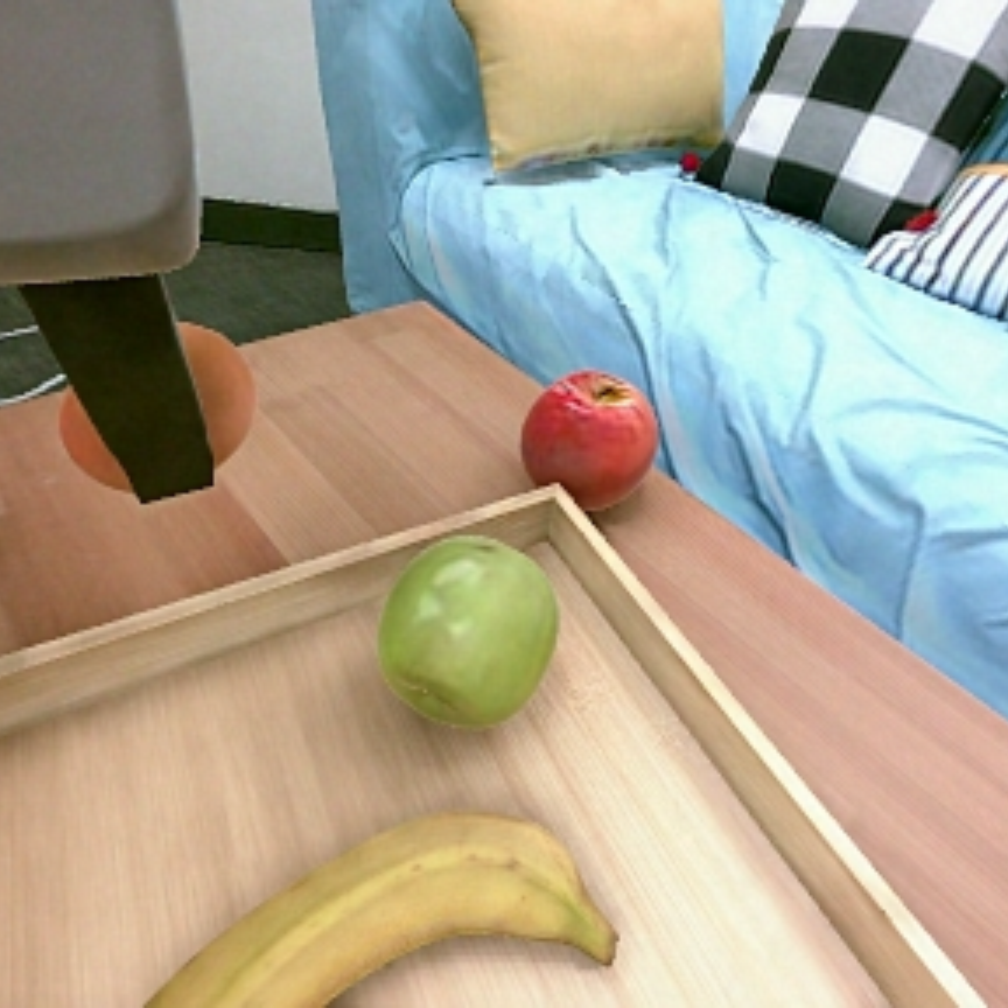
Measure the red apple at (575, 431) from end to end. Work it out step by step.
True span ≈ 7.3 cm
Edge pixels: (530, 409), (650, 469)
Span in the image = √((650 - 530)² + (469 - 409)²) = 134 px
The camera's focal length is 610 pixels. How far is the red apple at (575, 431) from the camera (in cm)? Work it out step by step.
Depth = focal length · true span / span in the image = 610 · 7.3 / 134 = 33.2 cm
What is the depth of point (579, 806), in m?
0.24
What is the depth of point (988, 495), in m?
0.48
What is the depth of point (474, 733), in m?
0.25
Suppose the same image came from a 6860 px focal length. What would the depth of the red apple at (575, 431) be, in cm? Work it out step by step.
Depth = focal length · true span / span in the image = 6860 · 7.3 / 134 = 373.7 cm
